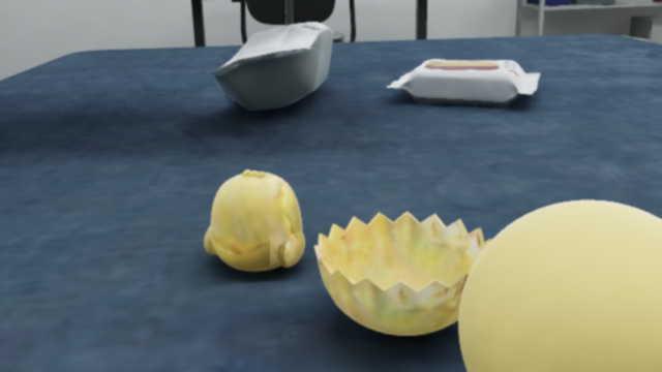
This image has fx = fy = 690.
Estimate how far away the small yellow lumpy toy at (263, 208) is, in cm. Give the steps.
True size ≈ 3.2 cm
Endpoints: (247, 270), (272, 174)
Size in pixels = √((272 − 247)² + (270 − 174)²) = 99 px
Depth = focal length × true size ÷ size in pixels = 690 × 3.2 ÷ 99 = 22.3 cm
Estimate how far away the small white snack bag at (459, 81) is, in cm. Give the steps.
True size ≈ 10.0 cm
Endpoints: (395, 81), (537, 83)
Size in pixels = √((537 − 395)² + (83 − 81)²) = 142 px
Depth = focal length × true size ÷ size in pixels = 690 × 10.0 ÷ 142 = 48.6 cm
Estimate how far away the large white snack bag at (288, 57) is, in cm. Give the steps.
True size ≈ 7.9 cm
Endpoints: (236, 101), (326, 26)
Size in pixels = √((326 − 236)² + (101 − 26)²) = 117 px
Depth = focal length × true size ÷ size in pixels = 690 × 7.9 ÷ 117 = 46.6 cm
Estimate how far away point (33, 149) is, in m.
0.387
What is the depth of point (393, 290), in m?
0.163
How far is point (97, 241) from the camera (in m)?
0.254
